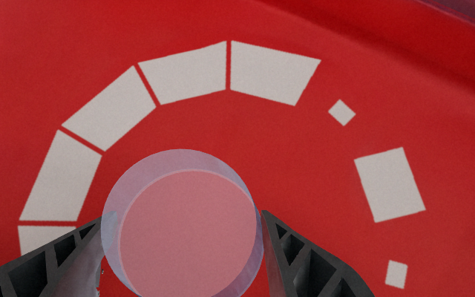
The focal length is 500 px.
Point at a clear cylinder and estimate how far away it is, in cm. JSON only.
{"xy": [170, 207], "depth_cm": 11.8}
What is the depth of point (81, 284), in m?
0.11
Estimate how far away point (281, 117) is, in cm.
18.4
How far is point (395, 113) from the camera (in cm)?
18.2
